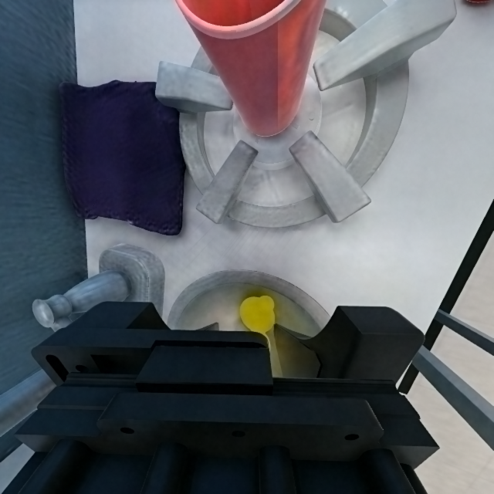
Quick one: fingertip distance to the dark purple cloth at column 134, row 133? 19.1 centimetres
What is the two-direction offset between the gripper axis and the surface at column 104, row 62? left: 11.3 centimetres, then up: 22.4 centimetres
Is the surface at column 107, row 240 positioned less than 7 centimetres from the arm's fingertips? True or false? false
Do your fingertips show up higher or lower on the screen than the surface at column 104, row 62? lower
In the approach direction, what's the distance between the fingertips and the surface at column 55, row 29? 5.2 centimetres
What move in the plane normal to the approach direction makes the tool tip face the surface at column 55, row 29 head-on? left: 14.4 centimetres, then up: 24.2 centimetres
